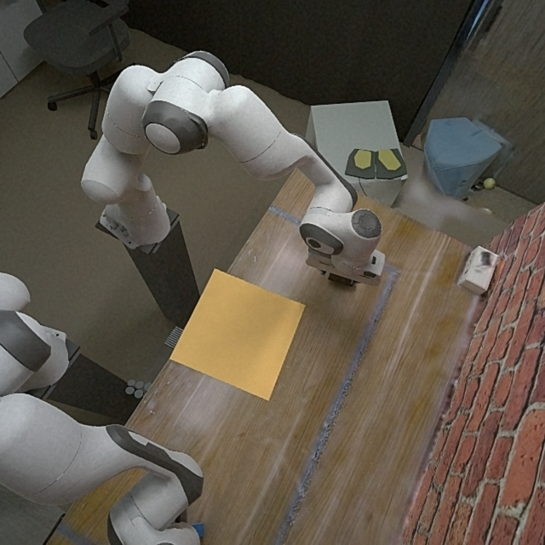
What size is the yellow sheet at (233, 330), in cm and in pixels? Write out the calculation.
Actual span ≈ 30.2 cm
Edge pixels: (191, 314), (286, 352)
Apparent span = √((286 − 191)² + (352 − 314)²) = 102 px
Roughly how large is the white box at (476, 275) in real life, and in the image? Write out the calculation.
Actual span ≈ 14.5 cm
Edge pixels: (471, 291), (487, 250)
Apparent span = √((487 − 471)² + (291 − 250)²) = 44 px
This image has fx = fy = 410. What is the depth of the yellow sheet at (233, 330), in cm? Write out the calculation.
Depth = focal length × actual span ÷ apparent span = 410 × 30.2 ÷ 102 = 121.4 cm
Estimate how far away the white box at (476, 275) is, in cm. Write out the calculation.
Depth = focal length × actual span ÷ apparent span = 410 × 14.5 ÷ 44 = 135.1 cm
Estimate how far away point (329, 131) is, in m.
2.257
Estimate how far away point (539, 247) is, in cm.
112.3
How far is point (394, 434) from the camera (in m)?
1.111
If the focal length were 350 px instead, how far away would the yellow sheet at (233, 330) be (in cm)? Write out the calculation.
Depth = focal length × actual span ÷ apparent span = 350 × 30.2 ÷ 102 = 103.6 cm
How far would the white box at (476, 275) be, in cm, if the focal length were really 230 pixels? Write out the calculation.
Depth = focal length × actual span ÷ apparent span = 230 × 14.5 ÷ 44 = 75.8 cm
